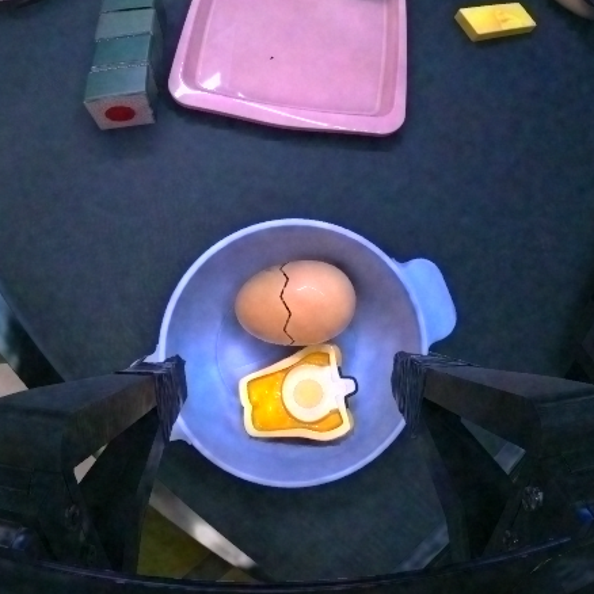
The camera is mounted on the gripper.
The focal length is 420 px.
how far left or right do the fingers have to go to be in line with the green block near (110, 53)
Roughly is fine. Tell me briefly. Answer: Should be 10 cm to the left.
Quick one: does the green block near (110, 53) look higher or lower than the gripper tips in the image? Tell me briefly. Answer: The green block near (110, 53) is higher in the image.
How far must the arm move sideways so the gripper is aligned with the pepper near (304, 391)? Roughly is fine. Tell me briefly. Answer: Something like 1 cm to the right.
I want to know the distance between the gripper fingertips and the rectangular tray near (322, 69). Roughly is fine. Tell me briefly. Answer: Looks like 21 cm.
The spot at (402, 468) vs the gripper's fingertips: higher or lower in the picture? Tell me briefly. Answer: In the picture, the spot at (402, 468) appears lower than the gripper's fingertips.
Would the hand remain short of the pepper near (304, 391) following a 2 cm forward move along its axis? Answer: yes
